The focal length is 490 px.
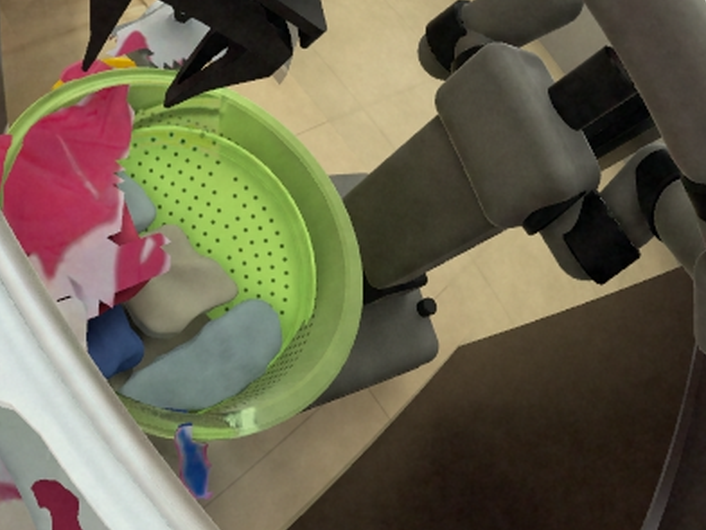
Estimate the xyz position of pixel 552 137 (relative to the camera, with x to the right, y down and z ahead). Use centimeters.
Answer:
(21.2, -13.4, 48.2)

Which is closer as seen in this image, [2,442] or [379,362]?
[2,442]

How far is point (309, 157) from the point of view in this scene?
0.58m

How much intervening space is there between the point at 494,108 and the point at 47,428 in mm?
512

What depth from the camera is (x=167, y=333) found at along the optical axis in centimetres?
51.0

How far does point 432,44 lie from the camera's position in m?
0.60

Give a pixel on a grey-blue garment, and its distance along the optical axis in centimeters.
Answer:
[203,362], 52.3 centimeters

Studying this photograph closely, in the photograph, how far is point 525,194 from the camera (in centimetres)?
51.0

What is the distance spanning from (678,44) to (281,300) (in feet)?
1.64

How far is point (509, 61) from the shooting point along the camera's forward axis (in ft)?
1.64

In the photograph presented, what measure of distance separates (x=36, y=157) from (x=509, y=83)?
496mm

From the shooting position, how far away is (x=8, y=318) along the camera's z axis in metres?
0.16

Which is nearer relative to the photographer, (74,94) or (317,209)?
(74,94)

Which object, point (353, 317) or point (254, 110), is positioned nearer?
point (353, 317)

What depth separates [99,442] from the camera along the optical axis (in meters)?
0.16

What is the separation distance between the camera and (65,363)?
16.1cm

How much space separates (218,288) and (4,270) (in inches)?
15.85

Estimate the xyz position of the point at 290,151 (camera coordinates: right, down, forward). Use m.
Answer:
(-0.073, -0.136, 0.578)
